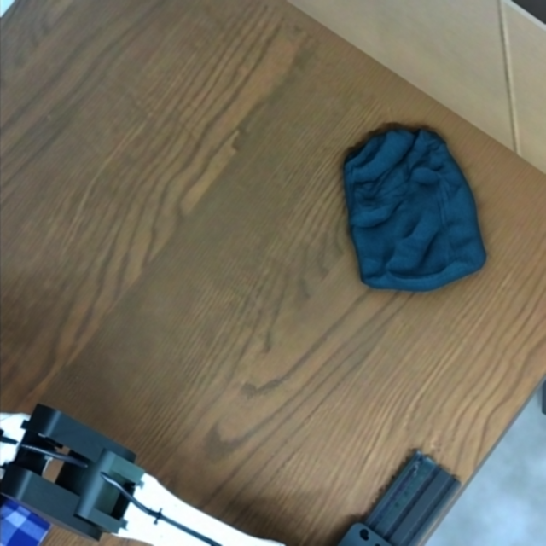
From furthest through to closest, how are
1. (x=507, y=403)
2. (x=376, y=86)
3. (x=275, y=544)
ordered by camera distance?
(x=376, y=86)
(x=507, y=403)
(x=275, y=544)

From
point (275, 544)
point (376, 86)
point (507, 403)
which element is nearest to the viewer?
point (275, 544)

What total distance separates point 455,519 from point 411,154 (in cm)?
81.7

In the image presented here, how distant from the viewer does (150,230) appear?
2278 mm

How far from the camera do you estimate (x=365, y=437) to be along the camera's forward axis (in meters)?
2.168

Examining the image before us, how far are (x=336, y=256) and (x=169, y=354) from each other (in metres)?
0.224

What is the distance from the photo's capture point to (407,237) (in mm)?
2199

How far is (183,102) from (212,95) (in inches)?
1.37

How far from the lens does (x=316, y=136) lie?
229.0 cm

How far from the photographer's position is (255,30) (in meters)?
2.344

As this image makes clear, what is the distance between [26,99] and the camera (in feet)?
7.719

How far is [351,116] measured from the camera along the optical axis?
7.521ft

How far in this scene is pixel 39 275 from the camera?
2.278 meters

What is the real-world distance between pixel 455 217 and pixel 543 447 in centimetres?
77.9

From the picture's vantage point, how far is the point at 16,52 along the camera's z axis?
2375 millimetres

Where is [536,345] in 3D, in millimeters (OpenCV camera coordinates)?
(296, 81, 2176)

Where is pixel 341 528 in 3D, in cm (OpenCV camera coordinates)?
(7.6, 28.2, 213.8)

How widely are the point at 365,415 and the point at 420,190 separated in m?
0.267

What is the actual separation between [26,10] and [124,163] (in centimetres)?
24.6

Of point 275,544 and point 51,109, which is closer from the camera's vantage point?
point 275,544

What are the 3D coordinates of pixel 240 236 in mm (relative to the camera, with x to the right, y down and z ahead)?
(-38, -42, 2262)
